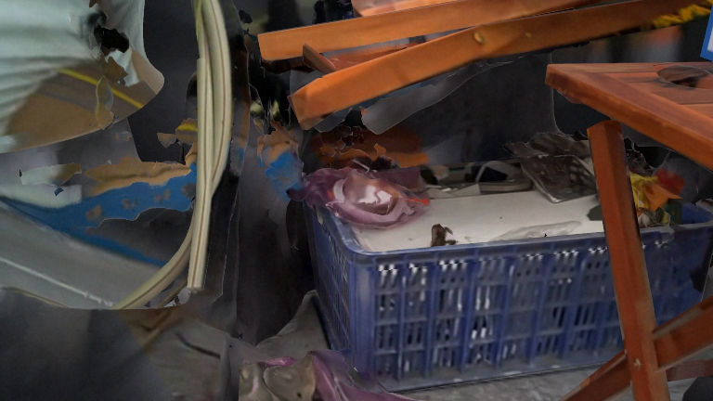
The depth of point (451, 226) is 1.075 m.
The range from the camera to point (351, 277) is 0.936 m.
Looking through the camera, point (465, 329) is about 0.986 m away.
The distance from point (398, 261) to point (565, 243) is 0.257 m.
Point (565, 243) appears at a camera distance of 0.951 m.
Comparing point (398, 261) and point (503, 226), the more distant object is point (503, 226).
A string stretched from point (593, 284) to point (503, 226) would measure 0.168 m.
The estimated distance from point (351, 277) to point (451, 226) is 0.226 m.
